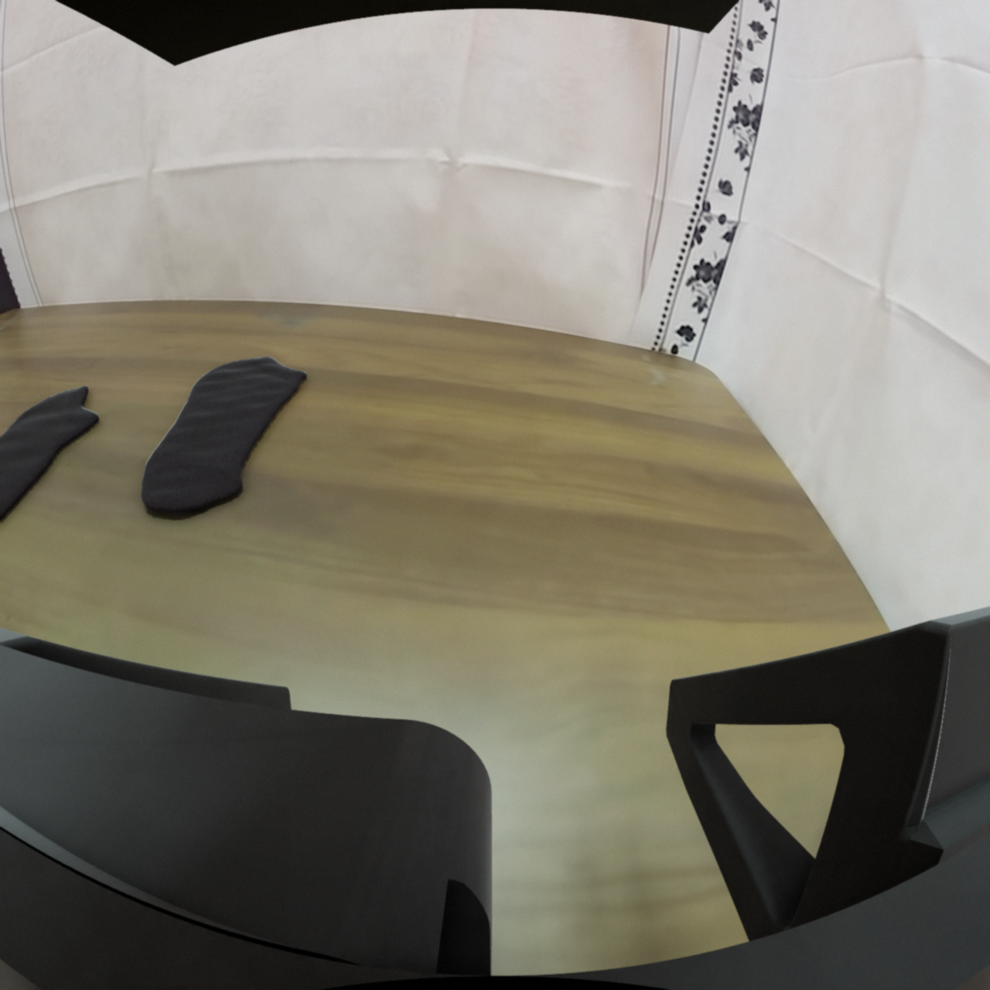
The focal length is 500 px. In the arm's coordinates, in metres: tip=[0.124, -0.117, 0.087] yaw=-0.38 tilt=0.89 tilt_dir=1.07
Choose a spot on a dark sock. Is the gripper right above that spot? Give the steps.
Dark sock: pixel (39, 438)
Where the gripper would land: (451, 804)
Offset right in the image ≈ -0.311 m
Offset up in the image ≈ 0.166 m
Image right, in the arm's axes = (cos(yaw), sin(yaw)) = (cos(-0.38), sin(-0.38)) = (0.929, -0.371)
Image up, in the arm's axes = (-sin(yaw), cos(yaw)) = (0.371, 0.929)
Move = offset right × image right + offset up × image up = -0.311 × (0.929, -0.371) + 0.166 × (0.371, 0.929) = (-0.227, 0.270) m
Target = tip + move = (0.124, -0.117) + (-0.227, 0.270) = (-0.103, 0.153) m
Length of the move = √((-0.227)² + 0.270²) = 0.353 m
Lined up (within 0.02 m)? 0.353 ≥ 0.02, so no
